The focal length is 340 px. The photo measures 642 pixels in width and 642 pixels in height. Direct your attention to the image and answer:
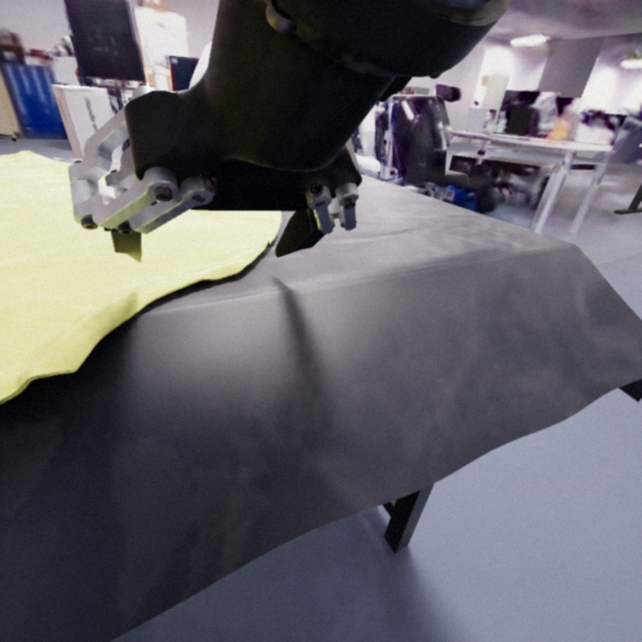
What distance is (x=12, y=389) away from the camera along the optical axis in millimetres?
140

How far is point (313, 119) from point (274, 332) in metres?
0.143

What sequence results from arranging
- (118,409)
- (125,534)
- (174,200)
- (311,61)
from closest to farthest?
1. (311,61)
2. (174,200)
3. (125,534)
4. (118,409)

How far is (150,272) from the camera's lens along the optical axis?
0.791 ft

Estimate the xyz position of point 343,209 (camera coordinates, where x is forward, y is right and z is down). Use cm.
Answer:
(16.2, 1.1, -5.3)

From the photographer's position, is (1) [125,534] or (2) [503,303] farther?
(2) [503,303]

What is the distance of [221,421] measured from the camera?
182mm

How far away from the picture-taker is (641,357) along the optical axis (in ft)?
1.024

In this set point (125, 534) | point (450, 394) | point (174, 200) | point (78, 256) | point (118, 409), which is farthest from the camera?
point (78, 256)

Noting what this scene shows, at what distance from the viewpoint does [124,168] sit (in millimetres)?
144

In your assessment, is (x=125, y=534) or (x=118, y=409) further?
(x=118, y=409)

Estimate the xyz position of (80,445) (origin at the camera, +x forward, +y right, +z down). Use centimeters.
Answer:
(15.9, -11.3, 5.8)

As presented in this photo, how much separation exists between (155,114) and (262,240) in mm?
202

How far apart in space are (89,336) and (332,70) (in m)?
0.163

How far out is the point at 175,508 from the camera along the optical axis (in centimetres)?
15.9

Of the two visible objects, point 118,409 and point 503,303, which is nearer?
point 118,409

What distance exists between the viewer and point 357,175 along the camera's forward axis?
149 mm

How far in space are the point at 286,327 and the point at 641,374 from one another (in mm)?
319

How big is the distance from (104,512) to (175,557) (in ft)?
0.124

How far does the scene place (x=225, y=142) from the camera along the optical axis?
0.107 meters

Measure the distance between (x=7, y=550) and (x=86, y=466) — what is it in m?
0.037

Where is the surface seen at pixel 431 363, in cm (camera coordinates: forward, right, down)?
(24.1, 7.9, 3.0)

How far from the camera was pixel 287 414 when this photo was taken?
19.3 cm
